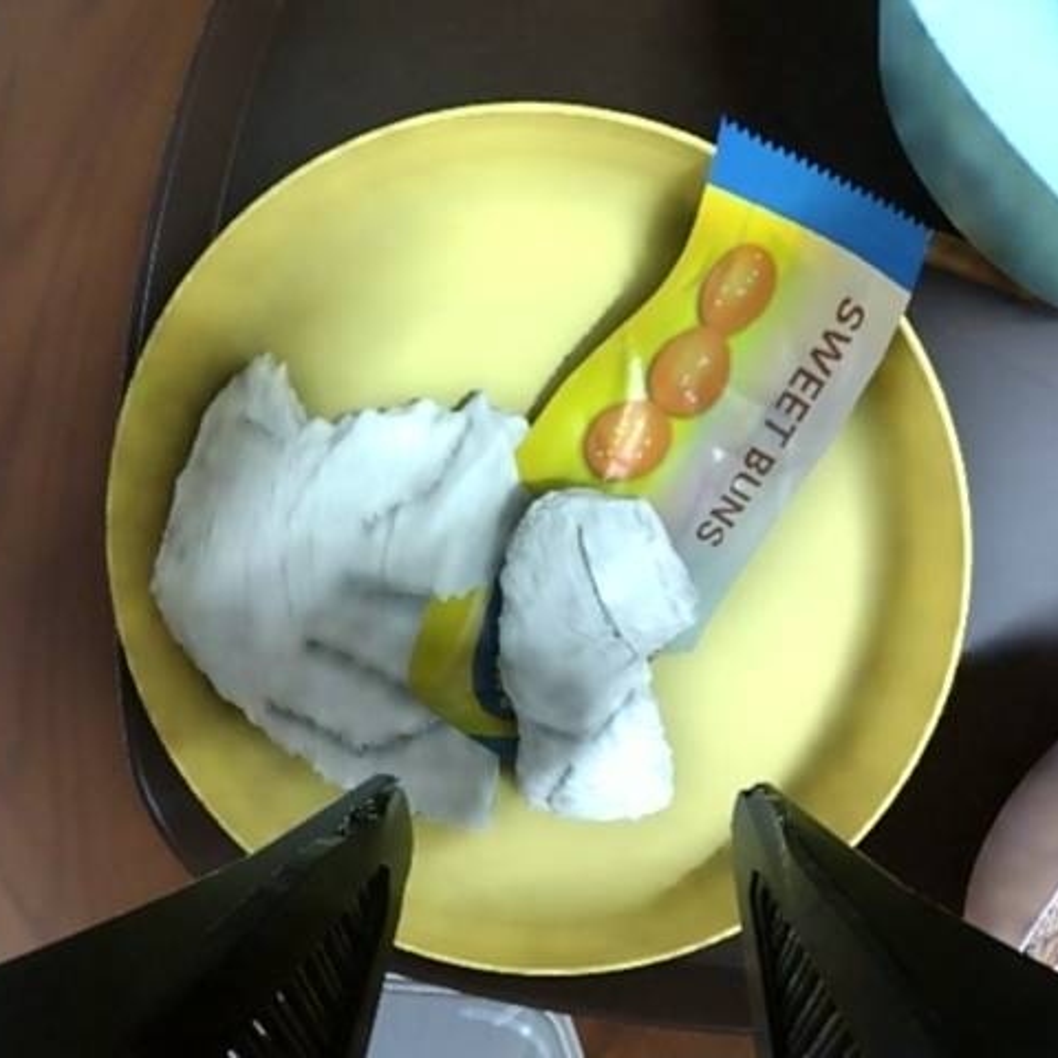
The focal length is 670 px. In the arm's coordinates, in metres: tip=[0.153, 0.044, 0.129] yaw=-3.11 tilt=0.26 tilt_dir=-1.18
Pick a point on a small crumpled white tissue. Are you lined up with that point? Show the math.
Small crumpled white tissue: at (627, 578)
Where the gripper would land: (605, 714)
Offset right in the image ≈ 0.003 m
Offset up in the image ≈ 0.028 m
Image right, in the arm's axes = (cos(yaw), sin(yaw)) = (cos(-3.11), sin(-3.11)) = (-1.000, -0.032)
Image up, in the arm's axes = (-sin(yaw), cos(yaw)) = (0.032, -1.000)
Move = offset right * image right + offset up * image up = 0.003 * (-1.000, -0.032) + 0.028 * (0.032, -1.000) = (-0.002, -0.028) m
Target = tip + move = (0.153, 0.044) + (-0.002, -0.028) = (0.151, 0.016) m
Length of the move = sqrt((-0.002)^2 + (-0.028)^2) = 0.028 m
Lined up (within 0.02 m)? 0.028 >= 0.02, so no
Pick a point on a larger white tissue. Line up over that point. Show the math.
Larger white tissue: at (283, 538)
Where the gripper would land: (605, 714)
Offset right in the image ≈ -0.069 m
Offset up in the image ≈ 0.031 m
Image right, in the arm's axes = (cos(yaw), sin(yaw)) = (cos(-3.11), sin(-3.11)) = (-1.000, -0.032)
Image up, in the arm's axes = (-sin(yaw), cos(yaw)) = (0.032, -1.000)
Move = offset right * image right + offset up * image up = -0.069 * (-1.000, -0.032) + 0.031 * (0.032, -1.000) = (0.070, -0.029) m
Target = tip + move = (0.153, 0.044) + (0.070, -0.029) = (0.223, 0.015) m
Length of the move = sqrt(0.070^2 + (-0.029)^2) = 0.076 m
Lined up already (within 0.02 m)? 0.076 >= 0.02, so no
